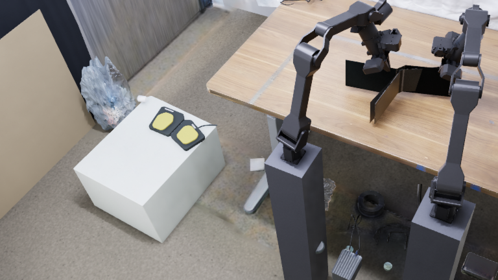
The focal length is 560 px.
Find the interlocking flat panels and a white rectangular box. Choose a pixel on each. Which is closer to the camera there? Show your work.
Interlocking flat panels: pixel (395, 82), depth ≈ 187.0 cm
White rectangular box: pixel (163, 163), depth ≈ 264.5 cm
Depths: 187.0 < 264.5
Closer: interlocking flat panels
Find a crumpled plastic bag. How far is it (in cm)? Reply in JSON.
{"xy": [100, 93], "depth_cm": 300.3}
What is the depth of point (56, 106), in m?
3.028
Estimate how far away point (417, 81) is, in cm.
189.7
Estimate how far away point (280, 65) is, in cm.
214.9
